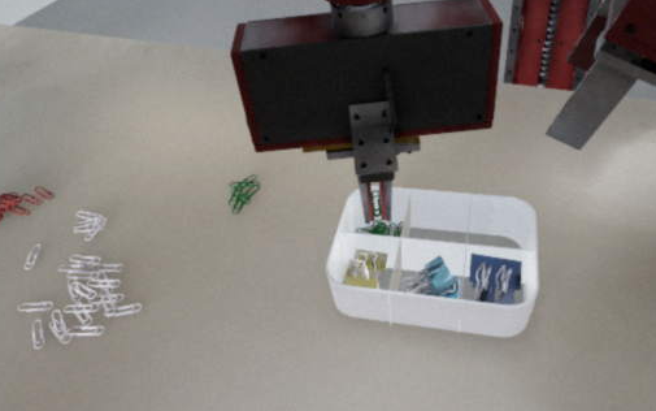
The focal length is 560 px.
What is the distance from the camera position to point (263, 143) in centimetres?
37.2

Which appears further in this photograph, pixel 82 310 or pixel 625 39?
pixel 82 310

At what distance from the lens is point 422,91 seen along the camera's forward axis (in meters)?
0.348

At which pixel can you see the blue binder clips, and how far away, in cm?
(489, 294), 40.3 cm

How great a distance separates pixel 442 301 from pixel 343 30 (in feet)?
0.617

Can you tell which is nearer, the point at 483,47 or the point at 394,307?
the point at 483,47

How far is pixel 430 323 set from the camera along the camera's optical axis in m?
0.399

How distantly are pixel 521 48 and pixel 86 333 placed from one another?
89.5 cm

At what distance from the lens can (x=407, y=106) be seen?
1.163ft

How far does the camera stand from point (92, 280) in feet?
1.559

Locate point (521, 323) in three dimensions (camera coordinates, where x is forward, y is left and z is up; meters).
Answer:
(0.381, -0.134, -0.081)

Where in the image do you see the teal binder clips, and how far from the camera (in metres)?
[438, 280], 0.406 metres

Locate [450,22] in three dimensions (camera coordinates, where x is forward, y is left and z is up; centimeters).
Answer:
(32.6, -7.2, 10.7)

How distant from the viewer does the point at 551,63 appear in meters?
1.020

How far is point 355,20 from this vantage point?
32.0 centimetres

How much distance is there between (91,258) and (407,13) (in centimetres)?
34.4

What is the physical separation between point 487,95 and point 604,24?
5.01 inches

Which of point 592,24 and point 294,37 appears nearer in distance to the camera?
point 294,37

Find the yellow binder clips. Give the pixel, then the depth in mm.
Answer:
[374,285], 422 mm

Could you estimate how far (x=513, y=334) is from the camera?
0.390 metres
